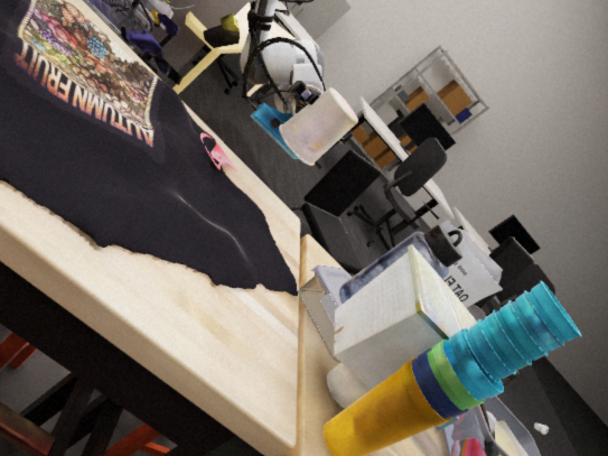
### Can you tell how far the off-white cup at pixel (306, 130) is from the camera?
Roughly 958 mm.

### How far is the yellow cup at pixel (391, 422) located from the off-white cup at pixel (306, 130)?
I get 519 mm.

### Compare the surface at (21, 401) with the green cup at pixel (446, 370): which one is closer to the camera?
That would be the green cup at pixel (446, 370).

